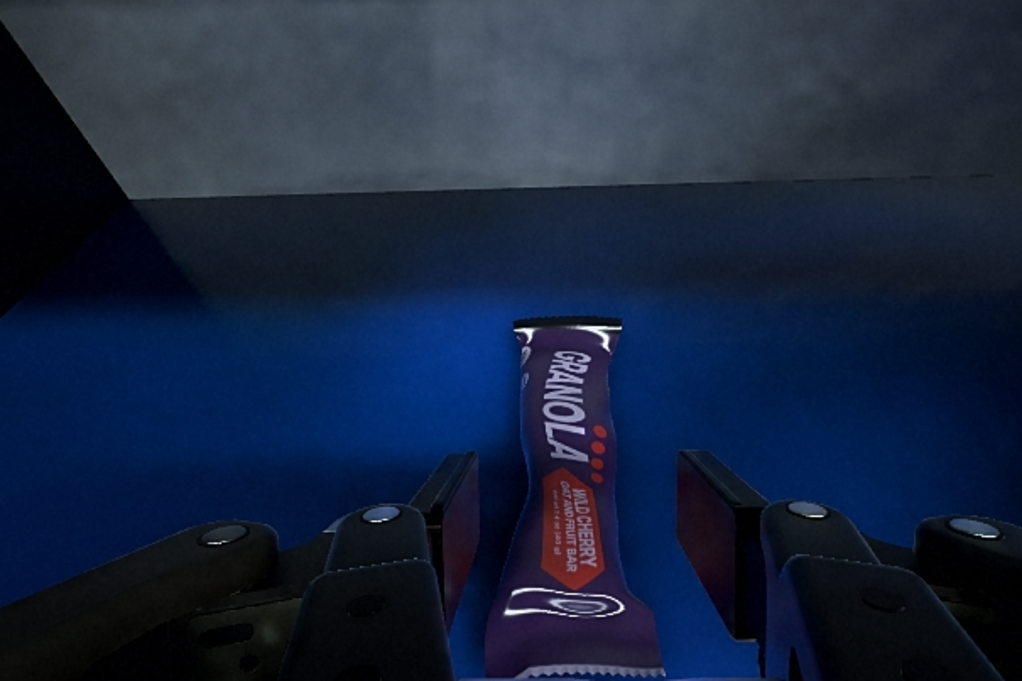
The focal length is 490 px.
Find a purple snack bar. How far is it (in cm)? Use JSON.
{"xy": [580, 595], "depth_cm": 14.9}
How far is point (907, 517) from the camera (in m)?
0.181
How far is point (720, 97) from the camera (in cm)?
30.9
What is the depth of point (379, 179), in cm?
34.4
